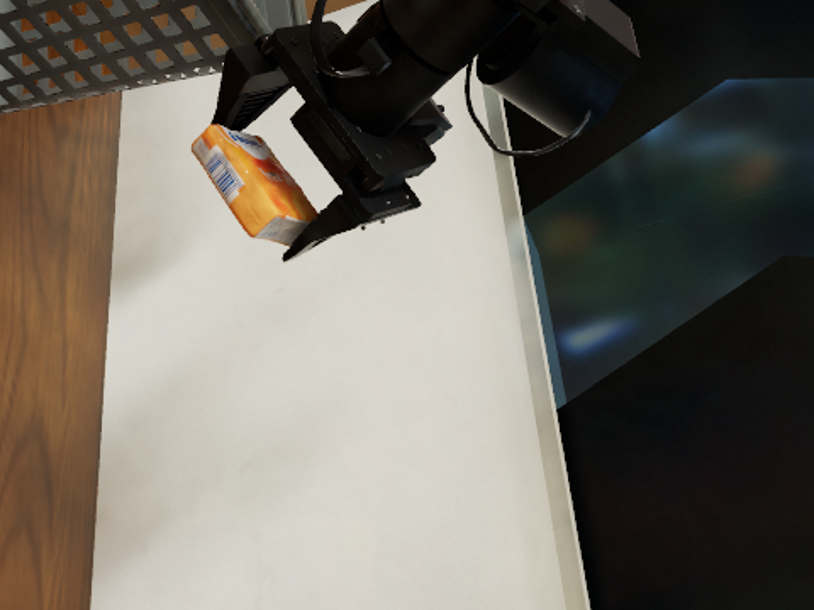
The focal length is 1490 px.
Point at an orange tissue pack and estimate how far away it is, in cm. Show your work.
Pixel: (273, 195)
Edge pixels: (209, 125), (294, 239)
Apparent span = sqrt((294 - 209)^2 + (239 - 125)^2) = 142 px
Physical span ≈ 8.0 cm
Depth = focal length * physical span / apparent span = 1490 * 8.0 / 142 = 83.9 cm
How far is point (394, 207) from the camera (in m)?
0.812
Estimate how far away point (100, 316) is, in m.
1.350
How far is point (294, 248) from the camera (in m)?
0.851
